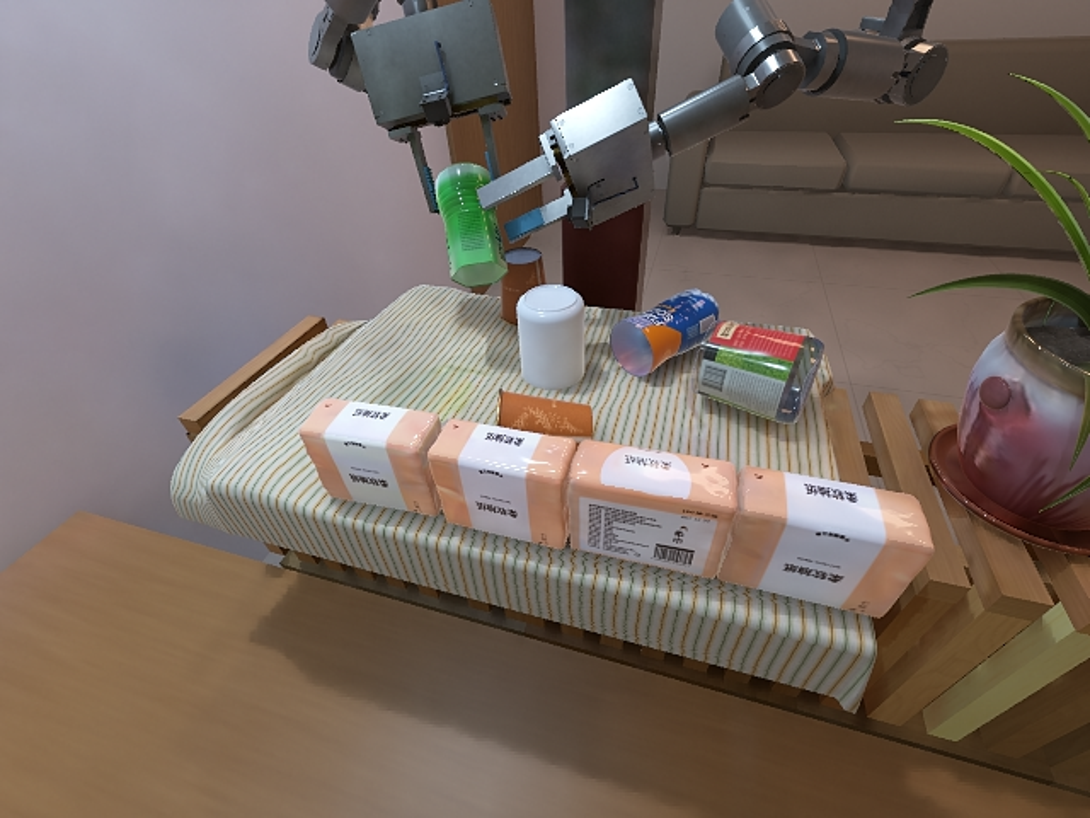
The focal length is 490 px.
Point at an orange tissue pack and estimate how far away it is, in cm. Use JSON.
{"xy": [869, 561], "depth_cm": 30.8}
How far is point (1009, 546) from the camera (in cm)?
40.7
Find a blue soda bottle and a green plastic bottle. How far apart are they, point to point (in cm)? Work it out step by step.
Blue soda bottle: pixel (685, 328), depth ≈ 55.0 cm
Green plastic bottle: pixel (453, 200), depth ≈ 52.8 cm
Difference across the image ≈ 29.0 cm
Depth difference = 55.0 − 52.8 = 2.2 cm
Distance = √(difference across the image² + depth difference²) = √(29.0² + 2.2²) = 29.1 cm
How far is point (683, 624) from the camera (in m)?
0.371
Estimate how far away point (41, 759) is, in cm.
56.6
